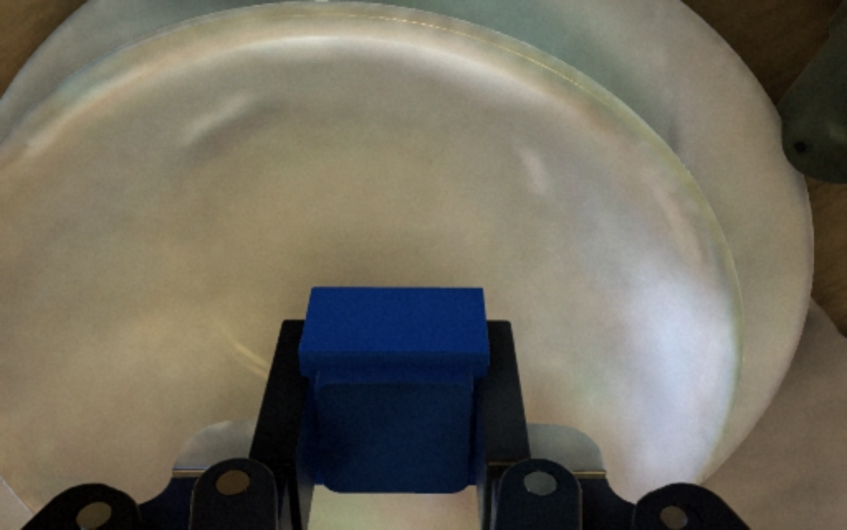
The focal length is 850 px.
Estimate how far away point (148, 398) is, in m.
0.185
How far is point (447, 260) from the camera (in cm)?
18.4
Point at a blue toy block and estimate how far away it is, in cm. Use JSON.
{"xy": [394, 423], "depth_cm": 14.4}
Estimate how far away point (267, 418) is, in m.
0.136
